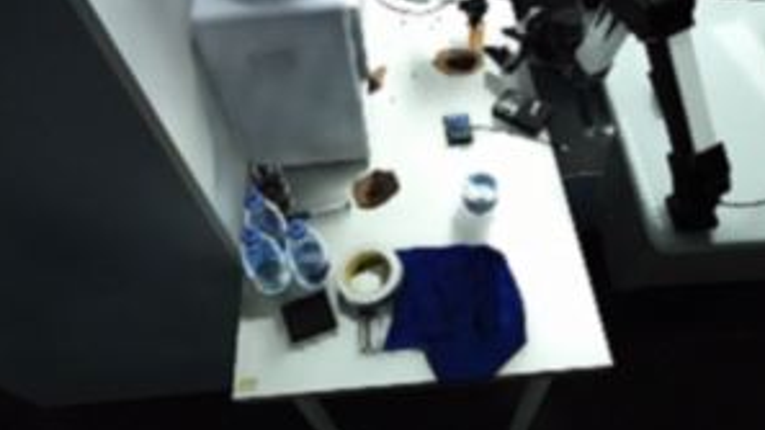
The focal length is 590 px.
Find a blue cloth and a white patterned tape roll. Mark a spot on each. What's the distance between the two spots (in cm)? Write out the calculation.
Blue cloth: at (457, 281), depth ≈ 101.5 cm
White patterned tape roll: at (392, 281), depth ≈ 99.1 cm
Difference in the image plane ≈ 11.0 cm
Depth difference = 101.5 - 99.1 = 2.4 cm
Distance = √(difference in the image plane² + depth difference²) = √(11.0² + 2.4²) = 11.3 cm
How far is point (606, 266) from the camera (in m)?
1.677
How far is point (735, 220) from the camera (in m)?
1.027
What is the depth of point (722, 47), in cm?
126.1
